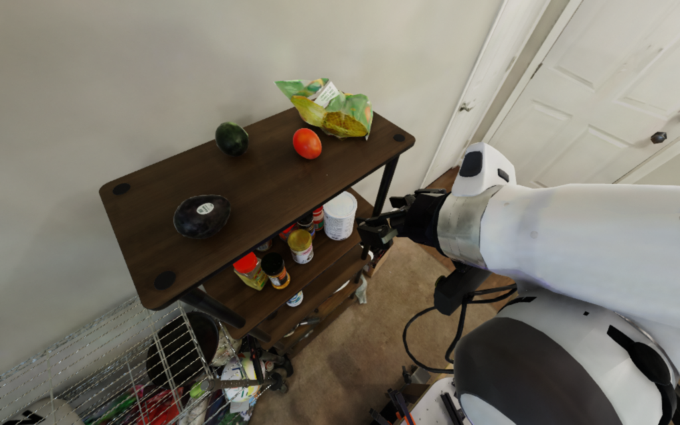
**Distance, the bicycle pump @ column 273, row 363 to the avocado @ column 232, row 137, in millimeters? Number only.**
1430

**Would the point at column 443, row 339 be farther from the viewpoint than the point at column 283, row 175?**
yes

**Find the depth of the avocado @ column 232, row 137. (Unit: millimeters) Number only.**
443

